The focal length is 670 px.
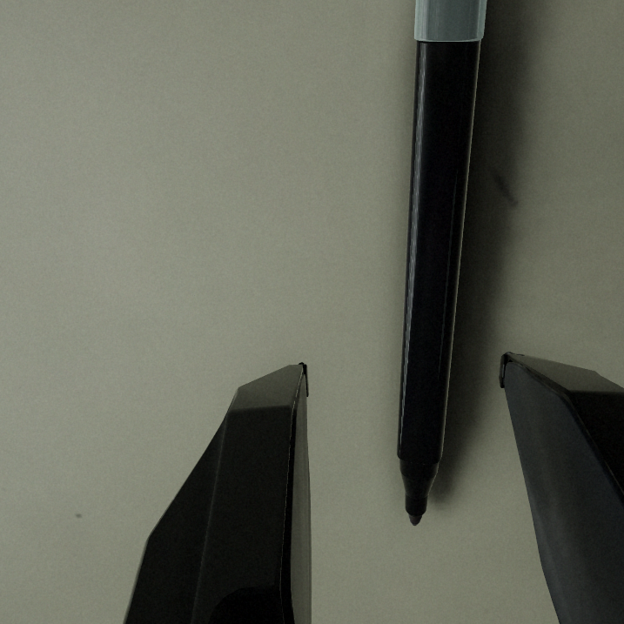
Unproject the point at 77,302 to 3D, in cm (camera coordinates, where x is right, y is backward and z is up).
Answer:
(-5.4, -15.5, 0.2)

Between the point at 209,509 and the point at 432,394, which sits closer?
the point at 209,509

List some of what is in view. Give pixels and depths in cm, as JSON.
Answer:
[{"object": "black marker", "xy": [452, 119], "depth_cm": 10.6}]

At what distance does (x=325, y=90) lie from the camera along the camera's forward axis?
118mm

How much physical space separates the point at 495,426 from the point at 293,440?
3.35 inches

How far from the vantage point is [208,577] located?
0.055 m

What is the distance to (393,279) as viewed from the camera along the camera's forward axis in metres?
0.134

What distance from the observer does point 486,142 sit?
0.116 m

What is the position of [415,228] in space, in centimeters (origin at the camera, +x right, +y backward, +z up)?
(1.8, -11.6, 1.4)

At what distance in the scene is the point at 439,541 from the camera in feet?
0.544

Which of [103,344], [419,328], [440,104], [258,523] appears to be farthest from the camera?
[103,344]

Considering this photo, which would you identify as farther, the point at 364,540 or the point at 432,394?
the point at 364,540

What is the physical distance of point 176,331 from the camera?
15.2 cm

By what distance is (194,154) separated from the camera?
13.0cm

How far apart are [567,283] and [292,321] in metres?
0.056

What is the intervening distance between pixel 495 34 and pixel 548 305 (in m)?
0.051

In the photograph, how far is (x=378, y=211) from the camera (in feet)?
0.417

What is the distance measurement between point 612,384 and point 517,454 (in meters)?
0.075
